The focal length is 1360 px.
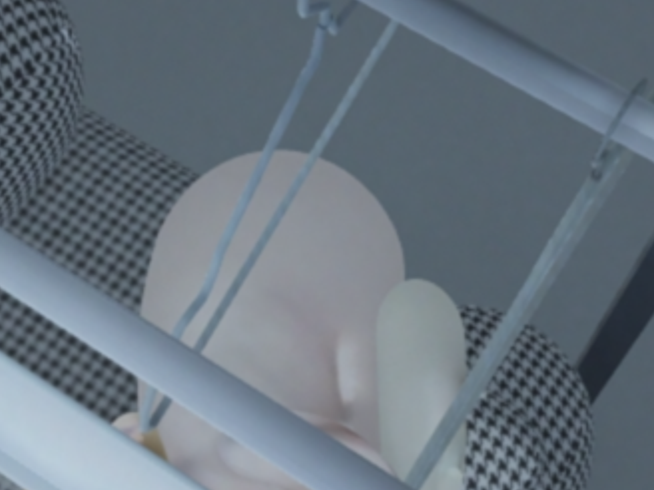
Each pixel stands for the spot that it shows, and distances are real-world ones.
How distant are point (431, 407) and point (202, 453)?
22.6cm

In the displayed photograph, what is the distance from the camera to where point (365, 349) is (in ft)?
4.508

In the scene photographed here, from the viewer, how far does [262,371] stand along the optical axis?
1.329 meters

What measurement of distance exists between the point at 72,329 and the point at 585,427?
1048 mm

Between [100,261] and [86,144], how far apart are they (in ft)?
0.526

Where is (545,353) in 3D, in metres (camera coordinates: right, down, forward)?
(0.245, 0.122, 1.531)

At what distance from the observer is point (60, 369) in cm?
150.8

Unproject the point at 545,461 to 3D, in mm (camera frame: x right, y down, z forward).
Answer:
(234, 232, 1468)

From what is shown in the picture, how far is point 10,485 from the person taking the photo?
4.771 ft

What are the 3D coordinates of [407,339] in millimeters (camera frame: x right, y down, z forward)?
(79, 92, 1328)

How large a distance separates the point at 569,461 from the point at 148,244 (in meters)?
0.534

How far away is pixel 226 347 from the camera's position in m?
1.341

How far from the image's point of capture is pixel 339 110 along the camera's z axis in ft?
2.823

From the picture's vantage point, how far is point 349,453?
0.549 meters

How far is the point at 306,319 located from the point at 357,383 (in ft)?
0.268

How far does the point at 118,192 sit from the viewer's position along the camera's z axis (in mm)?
1600

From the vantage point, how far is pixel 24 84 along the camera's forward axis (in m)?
1.428

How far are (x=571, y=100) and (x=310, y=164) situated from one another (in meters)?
0.250
